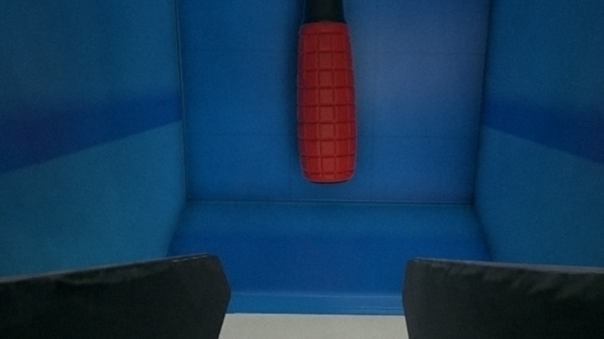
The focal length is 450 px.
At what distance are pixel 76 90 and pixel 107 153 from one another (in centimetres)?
2.1

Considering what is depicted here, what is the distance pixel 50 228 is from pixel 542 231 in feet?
0.429

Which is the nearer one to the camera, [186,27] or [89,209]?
[89,209]

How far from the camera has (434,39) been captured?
171 millimetres

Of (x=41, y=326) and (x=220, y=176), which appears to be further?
(x=220, y=176)

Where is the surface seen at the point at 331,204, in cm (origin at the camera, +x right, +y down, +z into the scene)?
(1.3, 1.5, 18.7)

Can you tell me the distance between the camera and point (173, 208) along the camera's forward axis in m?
0.178

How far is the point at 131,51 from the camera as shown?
142 mm

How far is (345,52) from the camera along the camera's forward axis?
15.8 centimetres

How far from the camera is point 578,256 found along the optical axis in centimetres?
11.0

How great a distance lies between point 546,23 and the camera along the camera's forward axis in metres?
0.128

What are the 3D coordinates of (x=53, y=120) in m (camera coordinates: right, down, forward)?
(-0.056, -0.011, 0.105)

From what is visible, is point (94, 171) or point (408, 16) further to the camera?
point (408, 16)

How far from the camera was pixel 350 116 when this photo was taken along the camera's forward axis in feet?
0.529

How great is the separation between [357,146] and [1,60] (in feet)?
0.405

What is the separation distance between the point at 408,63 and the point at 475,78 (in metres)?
0.027

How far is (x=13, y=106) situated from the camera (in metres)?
0.093
